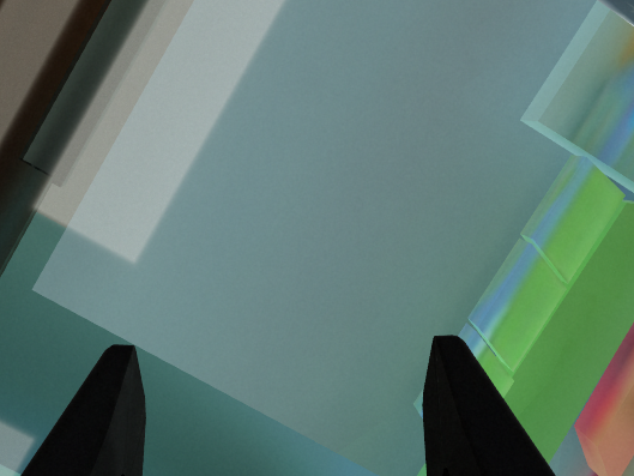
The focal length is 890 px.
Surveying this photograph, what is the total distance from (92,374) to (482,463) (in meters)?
0.045

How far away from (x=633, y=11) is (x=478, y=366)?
153 mm

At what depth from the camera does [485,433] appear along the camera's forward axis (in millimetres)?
88

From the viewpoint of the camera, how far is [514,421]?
0.295 ft

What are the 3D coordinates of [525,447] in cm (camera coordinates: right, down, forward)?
(2.0, 2.0, 8.6)

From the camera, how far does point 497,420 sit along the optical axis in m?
0.090

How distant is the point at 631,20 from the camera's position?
0.754 feet

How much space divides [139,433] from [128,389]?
11 mm

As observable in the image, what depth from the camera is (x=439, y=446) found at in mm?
103

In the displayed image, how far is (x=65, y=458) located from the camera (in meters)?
0.087

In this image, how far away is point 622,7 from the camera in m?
0.224

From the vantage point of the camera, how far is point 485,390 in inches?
3.73

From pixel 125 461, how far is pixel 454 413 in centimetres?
3.8

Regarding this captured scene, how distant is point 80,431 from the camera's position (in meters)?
0.091

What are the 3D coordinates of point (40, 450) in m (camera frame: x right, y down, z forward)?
(-0.028, 0.021, 0.088)

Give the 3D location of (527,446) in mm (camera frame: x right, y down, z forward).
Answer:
(20, 20, 86)
